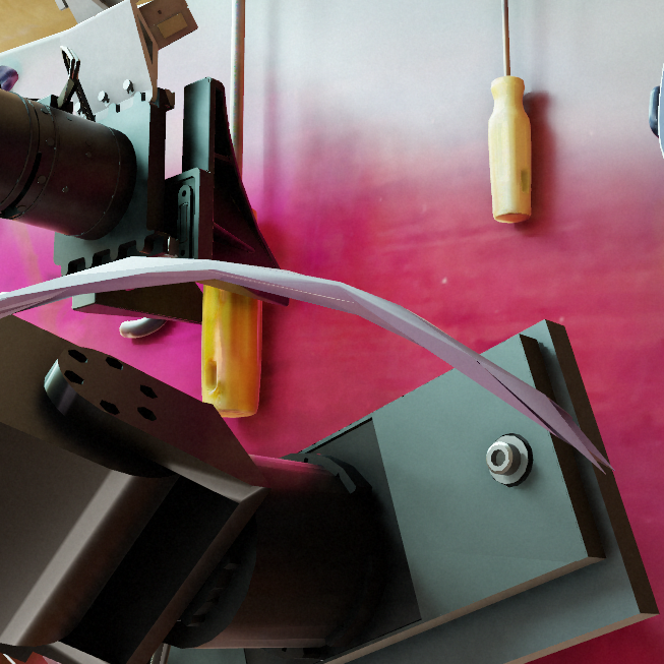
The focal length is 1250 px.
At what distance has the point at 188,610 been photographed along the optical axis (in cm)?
38.5

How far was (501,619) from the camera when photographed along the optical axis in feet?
1.30

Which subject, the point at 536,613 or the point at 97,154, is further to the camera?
the point at 97,154

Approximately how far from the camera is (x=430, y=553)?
1.328 feet

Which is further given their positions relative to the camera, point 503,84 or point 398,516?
point 503,84

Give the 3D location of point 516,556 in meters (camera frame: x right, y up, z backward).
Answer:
(0.056, -0.068, -0.383)

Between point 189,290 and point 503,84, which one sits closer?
point 503,84

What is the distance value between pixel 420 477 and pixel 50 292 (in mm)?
149

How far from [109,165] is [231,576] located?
0.27 meters

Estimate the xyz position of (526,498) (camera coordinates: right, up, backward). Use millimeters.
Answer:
(60, -51, -384)

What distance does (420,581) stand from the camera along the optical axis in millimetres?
406

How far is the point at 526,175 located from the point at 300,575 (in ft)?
0.82

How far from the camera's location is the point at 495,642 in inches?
15.56

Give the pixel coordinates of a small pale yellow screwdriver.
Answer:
(503, 151)

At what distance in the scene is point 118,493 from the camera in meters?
0.35

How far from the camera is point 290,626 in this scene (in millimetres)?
399

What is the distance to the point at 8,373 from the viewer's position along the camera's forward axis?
353 mm

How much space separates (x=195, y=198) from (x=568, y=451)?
0.894ft
